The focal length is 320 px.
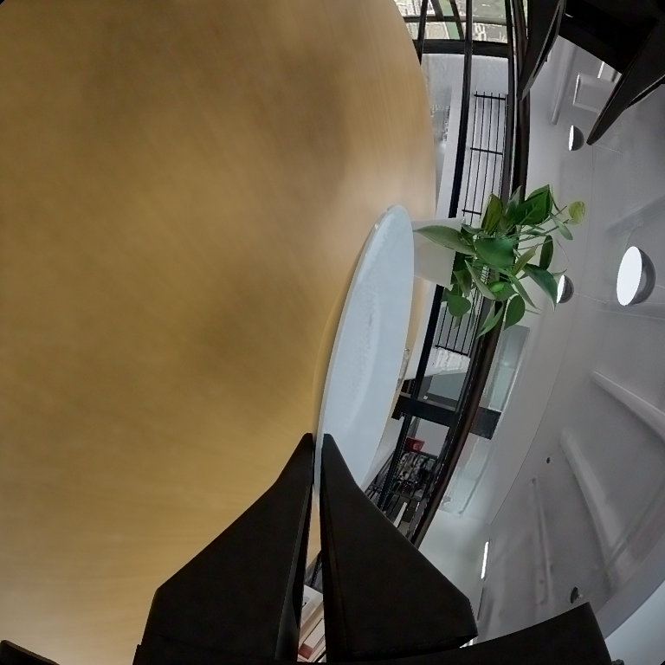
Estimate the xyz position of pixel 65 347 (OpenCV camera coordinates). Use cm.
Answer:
(-12.5, 0.7, 11.4)

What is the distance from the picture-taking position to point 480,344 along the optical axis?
90.5 centimetres

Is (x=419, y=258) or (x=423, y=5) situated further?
(x=423, y=5)

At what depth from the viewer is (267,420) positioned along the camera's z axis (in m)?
0.29

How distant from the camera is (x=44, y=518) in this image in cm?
10.3

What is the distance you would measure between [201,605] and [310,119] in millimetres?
292

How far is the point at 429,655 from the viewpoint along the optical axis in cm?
2.5

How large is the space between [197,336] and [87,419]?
0.09m

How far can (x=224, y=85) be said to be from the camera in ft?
0.48

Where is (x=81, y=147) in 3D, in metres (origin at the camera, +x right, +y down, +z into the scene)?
(-0.109, -0.081, 0.094)

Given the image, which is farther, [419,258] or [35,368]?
[419,258]

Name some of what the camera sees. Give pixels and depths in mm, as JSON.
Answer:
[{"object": "dark metal railing", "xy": [409, 407], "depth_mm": 1043}, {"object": "green plant", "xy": [449, 246], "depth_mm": 345}, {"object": "white dish", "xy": [358, 312], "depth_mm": 148}]

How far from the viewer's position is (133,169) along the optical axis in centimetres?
12.1

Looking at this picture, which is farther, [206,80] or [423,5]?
[423,5]

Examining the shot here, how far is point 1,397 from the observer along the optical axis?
0.09 metres

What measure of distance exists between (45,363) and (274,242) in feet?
0.59

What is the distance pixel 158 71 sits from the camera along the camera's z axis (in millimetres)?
108

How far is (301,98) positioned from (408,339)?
0.64 metres
